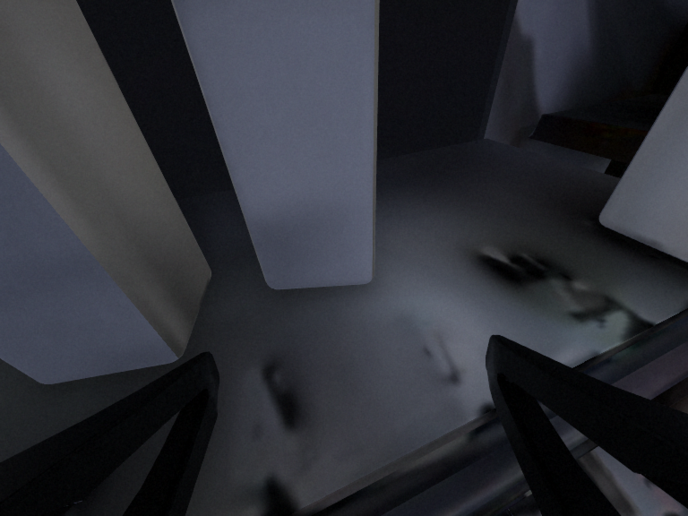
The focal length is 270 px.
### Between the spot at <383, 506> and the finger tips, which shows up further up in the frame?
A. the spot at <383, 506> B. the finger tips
B

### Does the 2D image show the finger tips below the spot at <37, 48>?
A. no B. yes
B

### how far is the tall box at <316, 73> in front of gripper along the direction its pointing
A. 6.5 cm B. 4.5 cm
B

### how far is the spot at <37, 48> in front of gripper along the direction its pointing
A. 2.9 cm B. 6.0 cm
A

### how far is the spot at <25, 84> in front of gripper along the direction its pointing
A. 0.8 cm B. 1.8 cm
B

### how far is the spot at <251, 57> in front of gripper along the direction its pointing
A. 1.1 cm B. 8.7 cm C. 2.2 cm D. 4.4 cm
D

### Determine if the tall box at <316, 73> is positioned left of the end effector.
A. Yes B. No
A

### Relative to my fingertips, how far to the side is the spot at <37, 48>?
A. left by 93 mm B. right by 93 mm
A

